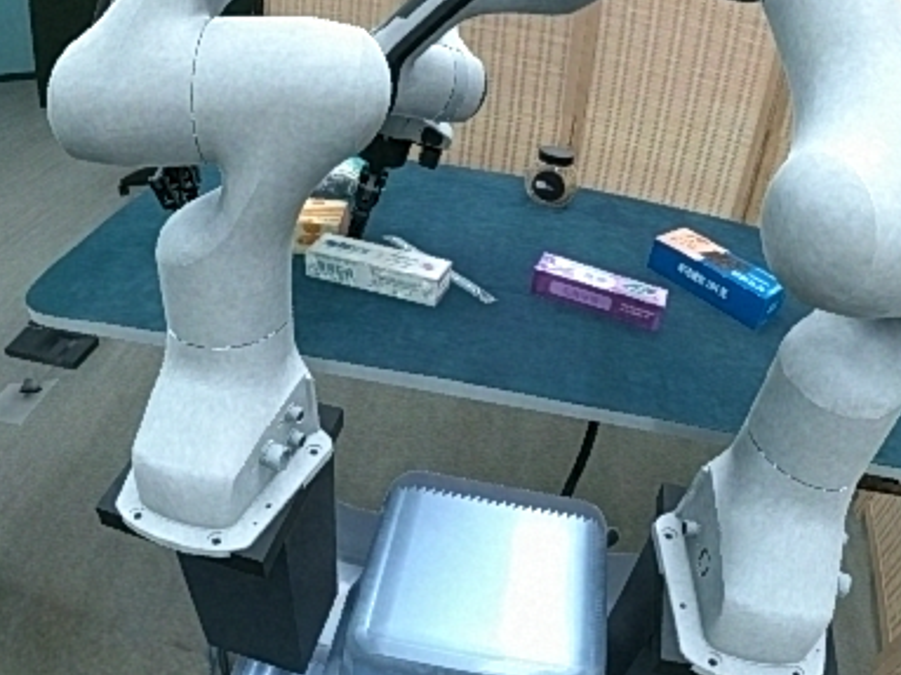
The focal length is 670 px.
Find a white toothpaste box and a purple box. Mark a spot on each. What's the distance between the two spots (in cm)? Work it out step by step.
White toothpaste box: at (368, 257), depth: about 88.4 cm
Purple box: at (551, 285), depth: about 91.0 cm
Gap in the image plane: about 25.3 cm
Depth gap = 91.0 - 88.4 = 2.6 cm
Distance = sqrt(gap in the image plane^2 + depth gap^2) = sqrt(25.3^2 + 2.6^2) = 25.4 cm
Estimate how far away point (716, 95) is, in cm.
141.6
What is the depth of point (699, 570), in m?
0.536
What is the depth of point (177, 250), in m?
0.463
